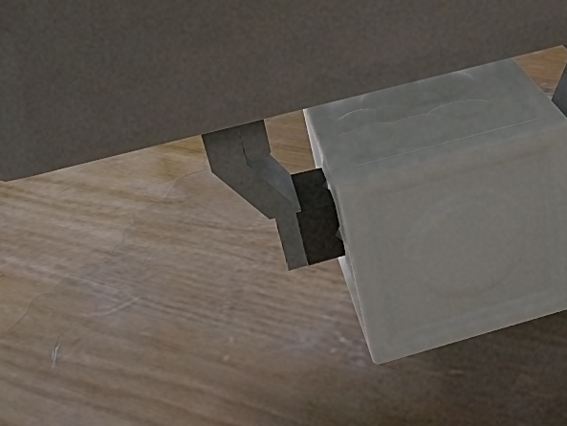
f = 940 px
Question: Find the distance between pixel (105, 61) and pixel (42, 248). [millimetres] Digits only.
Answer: 189

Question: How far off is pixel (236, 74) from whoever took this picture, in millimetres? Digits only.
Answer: 190

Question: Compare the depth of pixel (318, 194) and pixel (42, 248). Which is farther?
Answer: pixel (42, 248)

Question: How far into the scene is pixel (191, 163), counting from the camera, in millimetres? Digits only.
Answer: 394

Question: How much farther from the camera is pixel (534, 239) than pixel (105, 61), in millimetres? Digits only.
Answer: 31

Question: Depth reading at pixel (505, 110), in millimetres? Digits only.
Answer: 210

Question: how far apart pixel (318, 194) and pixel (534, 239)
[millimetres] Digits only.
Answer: 52

